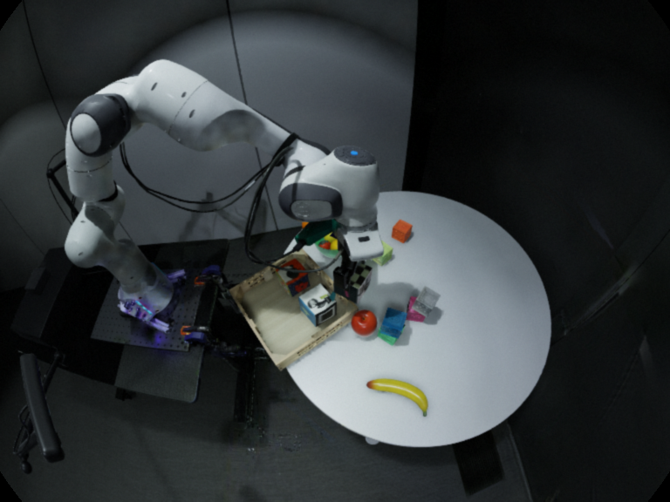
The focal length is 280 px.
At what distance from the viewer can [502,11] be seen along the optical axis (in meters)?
0.680

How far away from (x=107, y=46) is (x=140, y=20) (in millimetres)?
240

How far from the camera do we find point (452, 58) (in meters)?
1.156

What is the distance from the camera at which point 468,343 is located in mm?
728

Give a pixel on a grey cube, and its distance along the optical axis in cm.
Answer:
[429,301], 71.6 cm

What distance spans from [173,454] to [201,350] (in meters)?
1.053

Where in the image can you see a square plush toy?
[317, 297]

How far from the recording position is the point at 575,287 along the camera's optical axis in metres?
0.728

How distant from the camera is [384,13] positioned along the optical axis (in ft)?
3.425

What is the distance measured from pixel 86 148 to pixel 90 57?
1.399 m

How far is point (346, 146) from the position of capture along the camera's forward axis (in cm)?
45.1

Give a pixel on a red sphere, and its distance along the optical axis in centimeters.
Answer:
(360,327), 71.8 centimeters

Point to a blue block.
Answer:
(392, 328)

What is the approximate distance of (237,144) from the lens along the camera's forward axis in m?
1.496

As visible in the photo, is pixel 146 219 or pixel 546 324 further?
pixel 146 219

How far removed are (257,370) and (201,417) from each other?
439mm

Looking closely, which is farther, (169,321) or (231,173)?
(231,173)

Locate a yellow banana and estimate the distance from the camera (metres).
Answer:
(410, 390), 0.624 metres

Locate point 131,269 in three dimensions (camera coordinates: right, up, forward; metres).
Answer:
(-0.547, -0.050, 0.602)

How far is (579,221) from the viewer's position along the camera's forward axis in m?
0.679

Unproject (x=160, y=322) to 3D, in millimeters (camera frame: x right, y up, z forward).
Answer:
(-535, -219, 715)

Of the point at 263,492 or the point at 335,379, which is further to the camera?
the point at 263,492
